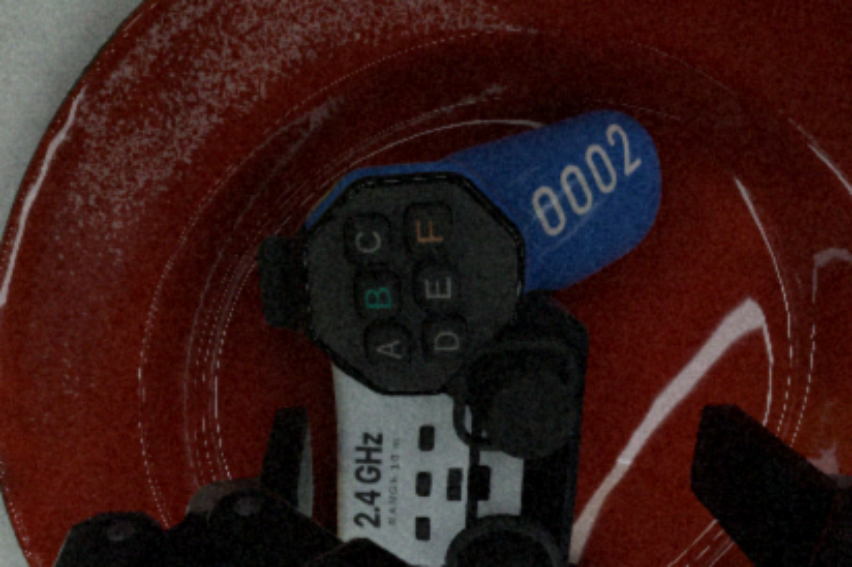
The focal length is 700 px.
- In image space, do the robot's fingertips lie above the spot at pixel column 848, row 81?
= no
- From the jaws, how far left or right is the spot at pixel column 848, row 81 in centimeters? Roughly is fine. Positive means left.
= -7
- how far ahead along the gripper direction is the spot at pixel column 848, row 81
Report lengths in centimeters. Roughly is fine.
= 1
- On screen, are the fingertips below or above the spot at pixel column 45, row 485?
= above
